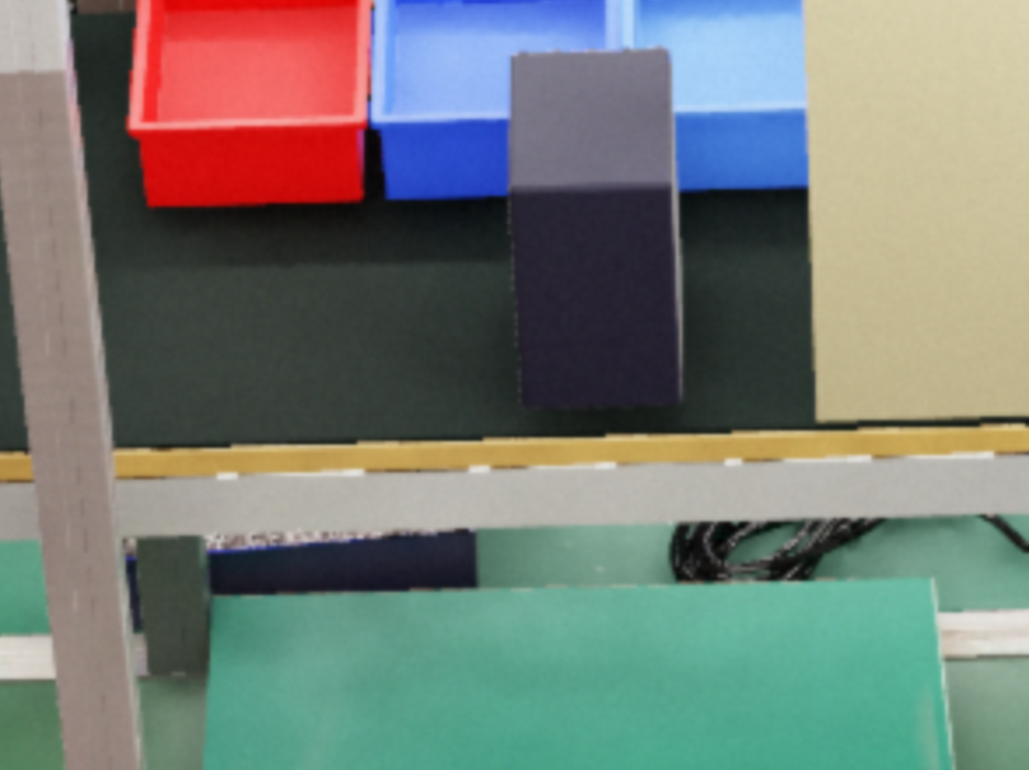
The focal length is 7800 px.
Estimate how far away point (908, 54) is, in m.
3.943
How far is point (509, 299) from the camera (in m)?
4.200
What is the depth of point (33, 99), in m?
3.942
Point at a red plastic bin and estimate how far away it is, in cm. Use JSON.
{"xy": [243, 40], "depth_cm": 440.3}
